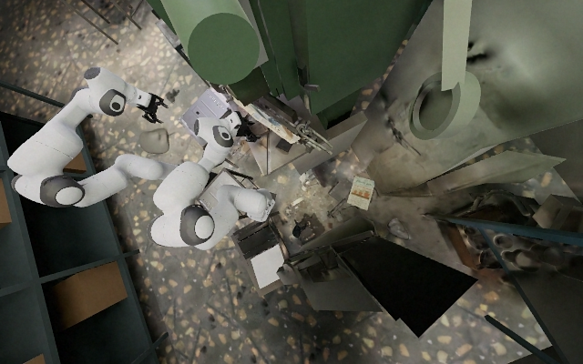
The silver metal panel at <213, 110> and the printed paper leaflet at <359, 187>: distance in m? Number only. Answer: 1.43
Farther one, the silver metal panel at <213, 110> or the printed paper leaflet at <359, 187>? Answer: printed paper leaflet
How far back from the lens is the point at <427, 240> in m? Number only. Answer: 1.56
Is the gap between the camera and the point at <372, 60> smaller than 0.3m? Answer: no
